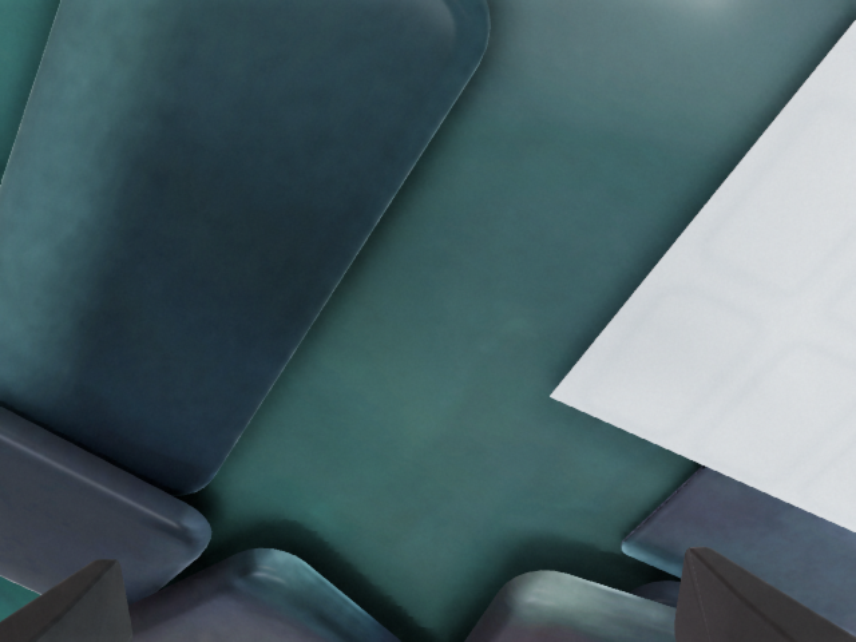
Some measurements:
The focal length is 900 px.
Query: By how much should the gripper move forward to bring its tips level with the point at column 665, row 201? Tell me briefly.
Result: 4.6 cm ahead.
Query: Would the gripper have to move left or right to meet the point at column 665, row 201? Tell me briefly.
Result: Right, judging by the image.
Query: How far does the TCP still need to travel forward to reach the level of the point at column 597, row 260? Tell me briefly.
Result: 5.0 cm forward.
Query: Is the gripper to the left of the point at column 597, row 260 in the image? Write 1 for yes and 0 for no.
Result: 1
Query: Which way and how far, horizontally and vertically, to line the fingers up with the point at column 419, row 84? Tell me briefly.
Result: Move 0.3 cm to the right and 5.6 cm up.
Query: To point my fingers straight at the point at column 665, row 201, up or down in my image? Tell me briefly.
Result: Up in the wrist-cam view.
